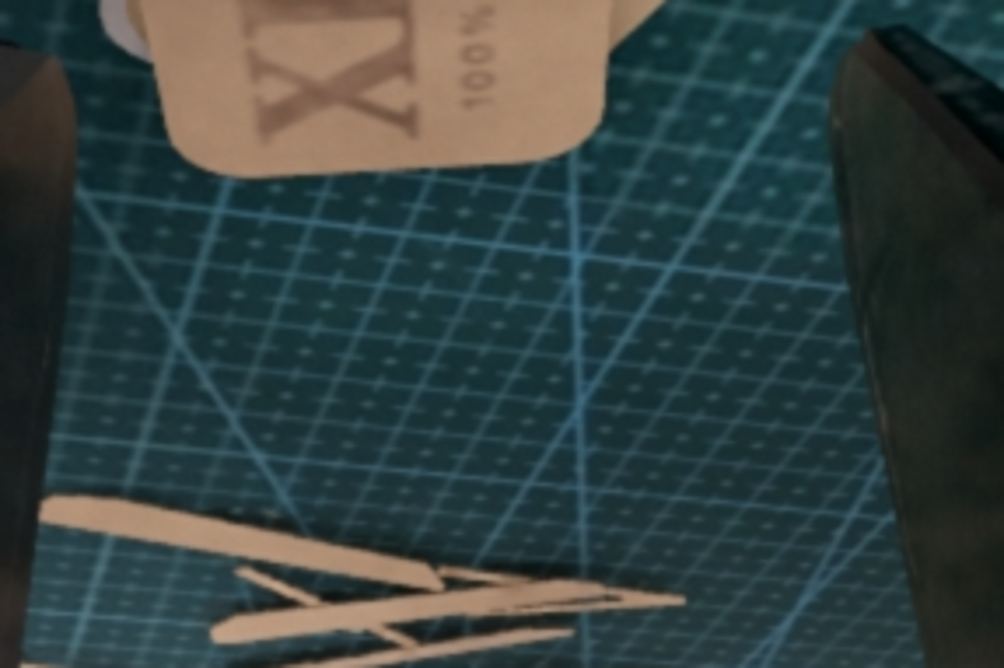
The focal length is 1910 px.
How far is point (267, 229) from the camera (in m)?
0.200
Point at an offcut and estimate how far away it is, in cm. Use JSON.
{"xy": [337, 620], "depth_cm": 26.8}
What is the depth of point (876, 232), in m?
0.137
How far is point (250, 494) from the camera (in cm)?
24.4
